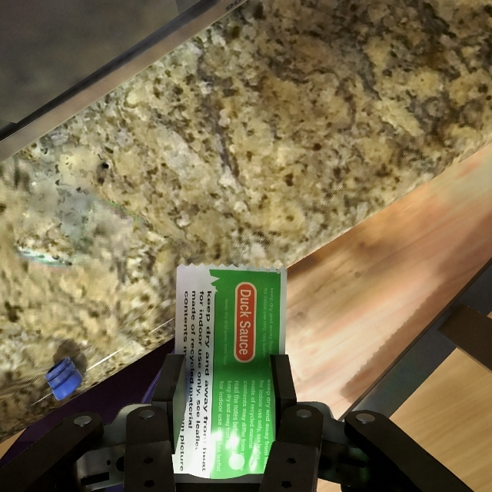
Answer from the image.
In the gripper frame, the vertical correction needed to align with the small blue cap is 10.0 cm down.
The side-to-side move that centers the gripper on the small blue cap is 12.8 cm to the left.
